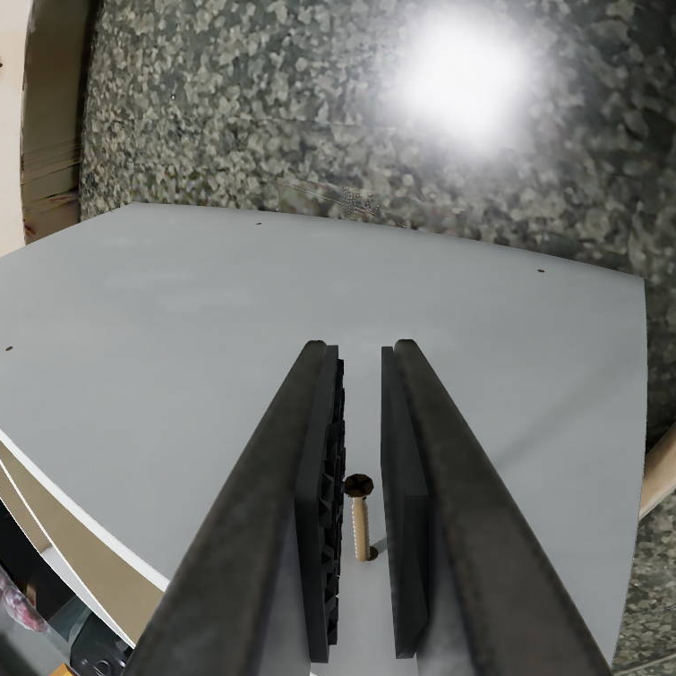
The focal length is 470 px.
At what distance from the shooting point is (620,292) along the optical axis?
21.1 centimetres

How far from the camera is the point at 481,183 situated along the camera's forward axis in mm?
261

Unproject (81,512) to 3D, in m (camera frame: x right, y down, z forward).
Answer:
(-0.069, 0.046, 0.109)

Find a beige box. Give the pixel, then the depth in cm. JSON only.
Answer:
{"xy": [24, 145], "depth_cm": 39.0}

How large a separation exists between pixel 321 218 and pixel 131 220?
173mm

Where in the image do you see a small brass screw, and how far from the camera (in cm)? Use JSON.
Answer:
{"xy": [353, 488], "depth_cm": 8.2}

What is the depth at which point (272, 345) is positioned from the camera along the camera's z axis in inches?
6.98

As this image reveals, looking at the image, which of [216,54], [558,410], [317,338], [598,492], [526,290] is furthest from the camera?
[216,54]

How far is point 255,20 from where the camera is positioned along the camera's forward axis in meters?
0.283

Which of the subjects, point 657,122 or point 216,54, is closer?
point 657,122

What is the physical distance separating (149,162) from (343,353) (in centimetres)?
34.3

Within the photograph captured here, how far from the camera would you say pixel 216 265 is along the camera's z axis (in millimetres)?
257

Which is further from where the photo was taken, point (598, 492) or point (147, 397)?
point (147, 397)

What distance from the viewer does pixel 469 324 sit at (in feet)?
0.607

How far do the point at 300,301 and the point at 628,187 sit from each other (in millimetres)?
184

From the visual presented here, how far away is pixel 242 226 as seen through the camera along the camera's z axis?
32.4 centimetres

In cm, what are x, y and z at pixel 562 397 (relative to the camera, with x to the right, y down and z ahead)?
(7.3, 1.9, 14.1)

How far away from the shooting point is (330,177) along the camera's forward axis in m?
0.314

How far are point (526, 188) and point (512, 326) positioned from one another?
11.0 cm
